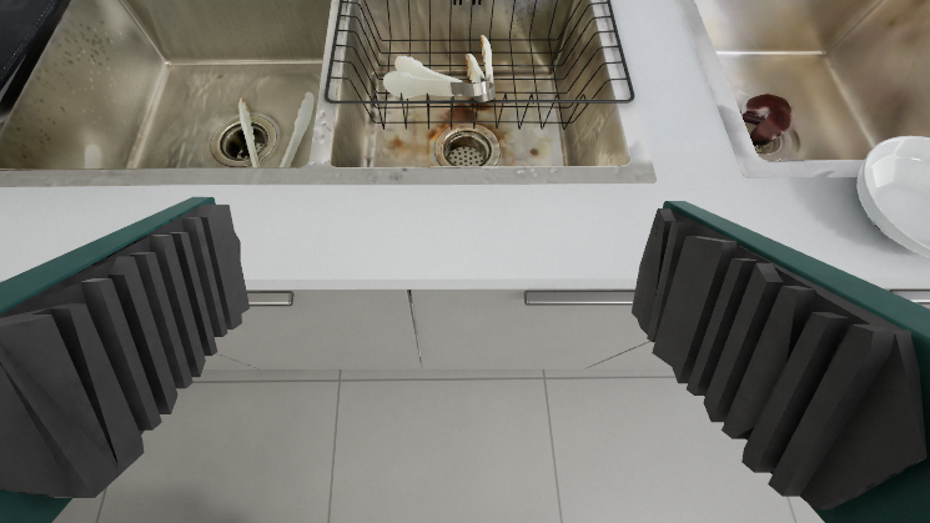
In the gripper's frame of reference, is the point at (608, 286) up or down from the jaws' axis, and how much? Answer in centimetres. down by 16.3 cm
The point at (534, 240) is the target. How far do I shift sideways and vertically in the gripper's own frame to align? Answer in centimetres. right by 10.3 cm, down by 11.8 cm
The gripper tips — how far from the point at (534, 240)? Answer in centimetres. 34.5 cm
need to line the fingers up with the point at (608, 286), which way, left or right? right
